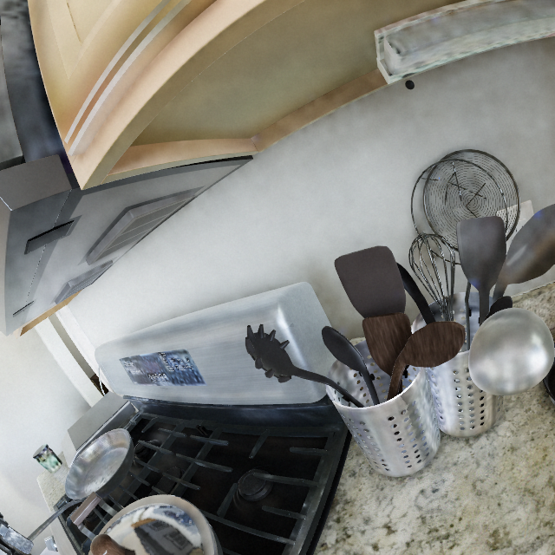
(1) What is the depth value of the grate seen at (323, 479)?
[A] 3.5 inches
[B] 6.8 inches
[C] 13.0 inches
Solution: [C] 13.0 inches
(2) I need to know: is the surface at (281, 205) over 30 inches from the camera?
[A] No
[B] Yes
Solution: [A] No
(3) Which one is closer to the lens, the dark utensil seen at (264, 343) or the silver ladle seen at (508, 342), in this image?
[A] the dark utensil
[B] the silver ladle
Solution: [B] the silver ladle
(4) Is the spatula seen at (364, 289) less than 30 inches away from where the picture was taken?
[A] Yes
[B] No
Solution: [A] Yes
(5) From where this photo was taken, how far away is the pan seen at (83, 507)?
[A] 10.7 inches
[B] 6.6 inches
Solution: [A] 10.7 inches
(6) Need to know the nearer one: the surface at (79, 460) or the surface at (231, 104).
[A] the surface at (231, 104)
[B] the surface at (79, 460)
Solution: [A] the surface at (231, 104)
(7) Which is at less depth: the surface at (326, 172) or the surface at (86, 236)?
[A] the surface at (86, 236)
[B] the surface at (326, 172)
Solution: [A] the surface at (86, 236)
